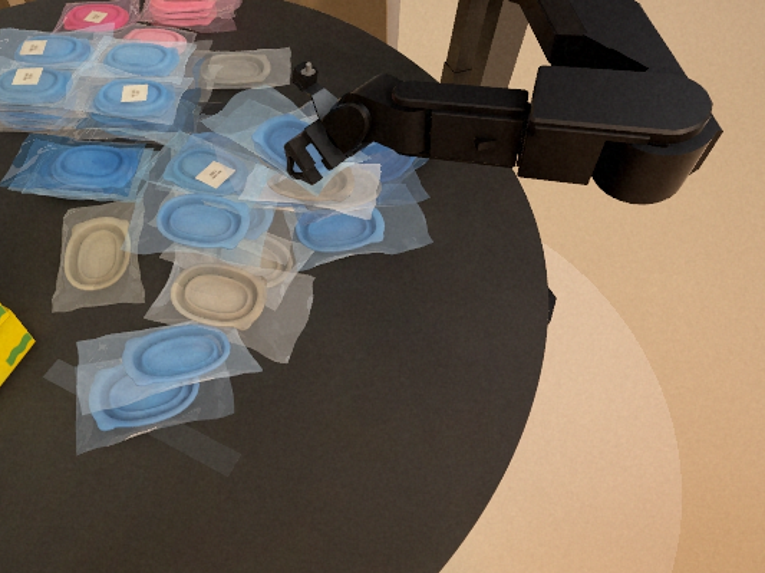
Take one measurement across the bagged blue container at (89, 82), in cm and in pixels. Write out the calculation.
True span ≈ 19.9 cm
Edges: (67, 83), (179, 102)
Span in the image = √((179 − 67)² + (102 − 83)²) = 114 px
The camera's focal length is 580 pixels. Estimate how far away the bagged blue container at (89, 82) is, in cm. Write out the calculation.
Depth = focal length × true span ÷ span in the image = 580 × 19.9 ÷ 114 = 101.2 cm
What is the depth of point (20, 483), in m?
0.698
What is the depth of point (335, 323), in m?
0.825
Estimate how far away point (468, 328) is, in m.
0.820
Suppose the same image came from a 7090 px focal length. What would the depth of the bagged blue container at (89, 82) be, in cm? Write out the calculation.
Depth = focal length × true span ÷ span in the image = 7090 × 19.9 ÷ 114 = 1237.6 cm
